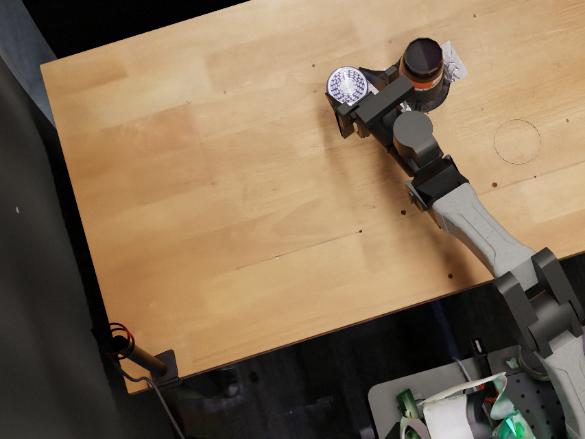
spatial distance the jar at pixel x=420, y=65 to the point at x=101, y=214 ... 0.6 m
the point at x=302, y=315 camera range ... 1.9 m
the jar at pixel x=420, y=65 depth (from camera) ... 1.9 m
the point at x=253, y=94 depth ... 2.0 m
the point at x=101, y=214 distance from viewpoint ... 2.0 m
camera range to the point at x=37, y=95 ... 3.0 m
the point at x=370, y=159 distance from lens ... 2.0 m
